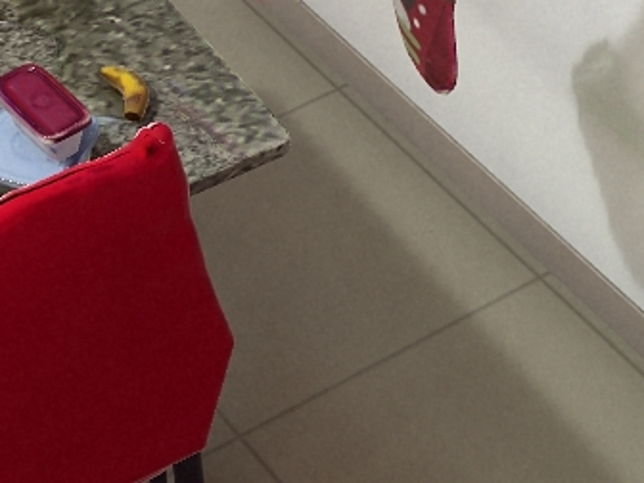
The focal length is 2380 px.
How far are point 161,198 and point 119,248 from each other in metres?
0.066

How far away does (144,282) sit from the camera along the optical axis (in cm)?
236.4

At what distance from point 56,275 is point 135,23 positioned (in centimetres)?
49.6

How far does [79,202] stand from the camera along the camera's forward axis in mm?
2223

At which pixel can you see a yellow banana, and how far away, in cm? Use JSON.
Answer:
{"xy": [131, 91], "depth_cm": 255.8}

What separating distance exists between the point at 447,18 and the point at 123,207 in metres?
0.602

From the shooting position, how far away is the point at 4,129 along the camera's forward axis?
2495mm

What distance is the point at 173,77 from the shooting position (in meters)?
2.613

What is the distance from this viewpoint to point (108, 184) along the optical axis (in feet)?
7.319

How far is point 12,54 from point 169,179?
1.484 ft

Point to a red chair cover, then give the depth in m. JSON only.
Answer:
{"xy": [106, 298], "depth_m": 2.344}

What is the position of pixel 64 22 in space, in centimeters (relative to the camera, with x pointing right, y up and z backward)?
(-29.3, 24.9, -268.9)

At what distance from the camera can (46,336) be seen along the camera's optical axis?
2328 mm

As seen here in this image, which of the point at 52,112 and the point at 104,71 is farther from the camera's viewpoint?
the point at 104,71

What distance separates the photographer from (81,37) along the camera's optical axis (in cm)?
266.8

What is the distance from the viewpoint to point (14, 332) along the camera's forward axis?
2293mm

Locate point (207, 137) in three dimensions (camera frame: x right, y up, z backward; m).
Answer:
(-0.122, 0.112, -2.542)

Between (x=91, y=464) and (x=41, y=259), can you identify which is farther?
(x=91, y=464)

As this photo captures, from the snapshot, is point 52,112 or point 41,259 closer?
point 41,259
